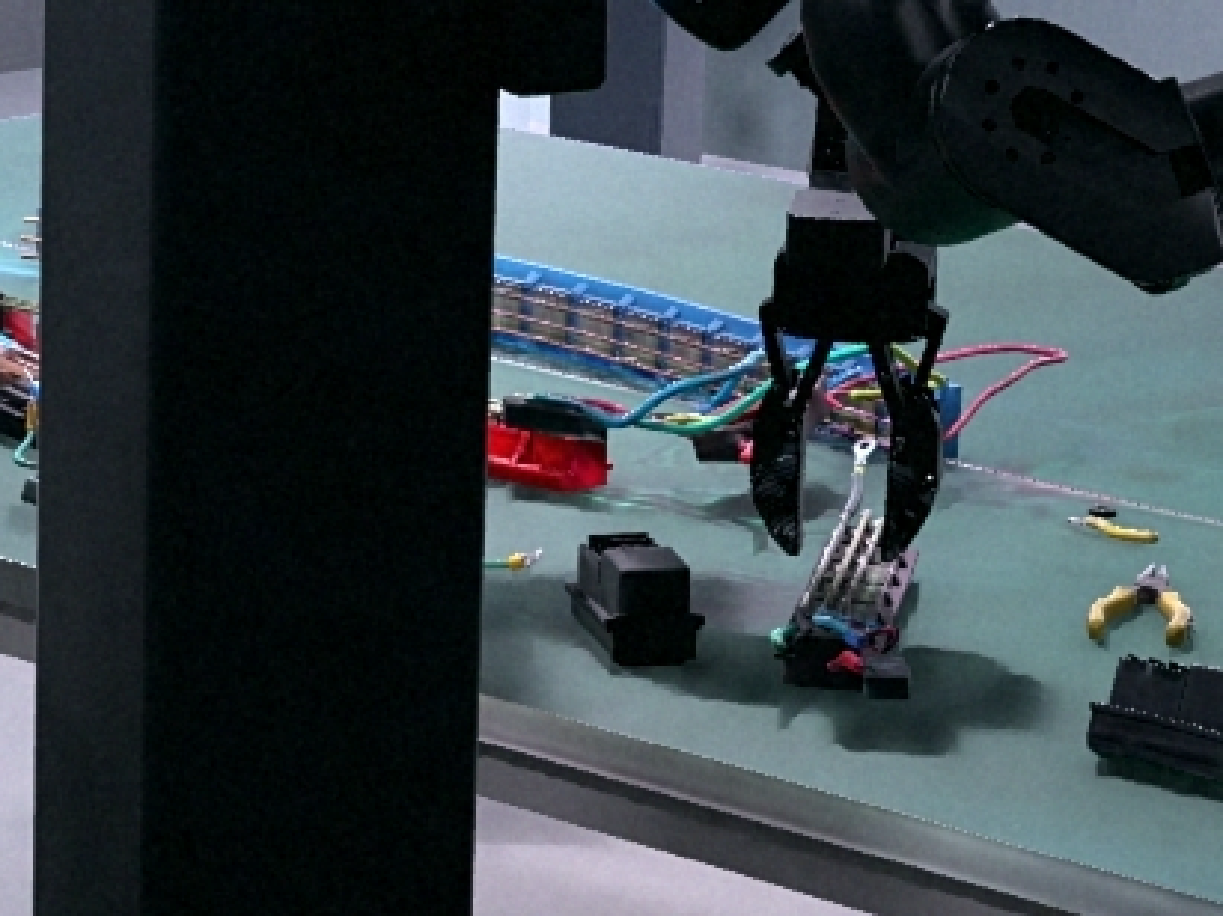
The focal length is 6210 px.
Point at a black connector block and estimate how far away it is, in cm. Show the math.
Location: (1221, 718)
Opposite edges: (1184, 778), (1206, 666)
Span in the image = sqrt((1206 - 1184)^2 + (778 - 666)^2) = 114 px
Physical span ≈ 5.5 cm
Depth = focal length * physical span / span in the image = 6210 * 5.5 / 114 = 299.6 cm
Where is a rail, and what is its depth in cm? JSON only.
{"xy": [4, 408], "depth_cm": 361.8}
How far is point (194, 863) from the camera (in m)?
2.744
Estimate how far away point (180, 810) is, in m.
2.734
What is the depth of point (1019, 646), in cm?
322.4
